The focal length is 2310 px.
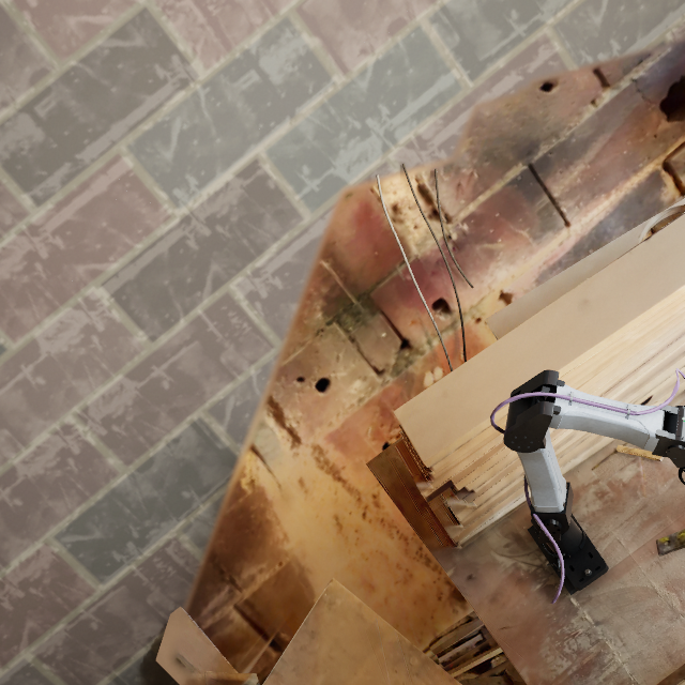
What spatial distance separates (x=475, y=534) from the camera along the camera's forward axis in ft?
13.941

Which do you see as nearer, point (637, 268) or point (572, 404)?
point (572, 404)

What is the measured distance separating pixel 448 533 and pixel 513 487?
146 mm

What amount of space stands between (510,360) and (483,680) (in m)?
1.068

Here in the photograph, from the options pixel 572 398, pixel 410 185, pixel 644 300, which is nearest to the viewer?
pixel 572 398

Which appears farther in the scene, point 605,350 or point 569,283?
point 569,283

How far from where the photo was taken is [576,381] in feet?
13.575

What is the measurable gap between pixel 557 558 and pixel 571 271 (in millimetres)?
674

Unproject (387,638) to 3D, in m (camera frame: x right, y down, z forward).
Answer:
(0.090, 0.588, 4.589)

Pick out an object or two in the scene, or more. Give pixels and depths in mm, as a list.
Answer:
- wooden boards [645,374]: 4203 mm

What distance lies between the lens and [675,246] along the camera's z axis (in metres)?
4.146

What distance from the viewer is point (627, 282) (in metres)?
4.151

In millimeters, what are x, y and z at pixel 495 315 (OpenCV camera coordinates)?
(300, -54, 4546)

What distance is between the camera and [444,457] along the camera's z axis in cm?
413.6

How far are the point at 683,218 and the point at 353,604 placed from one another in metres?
1.033

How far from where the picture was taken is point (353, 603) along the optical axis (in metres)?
4.583

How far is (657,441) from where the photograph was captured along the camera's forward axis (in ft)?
12.307

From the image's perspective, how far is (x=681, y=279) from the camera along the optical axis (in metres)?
4.089
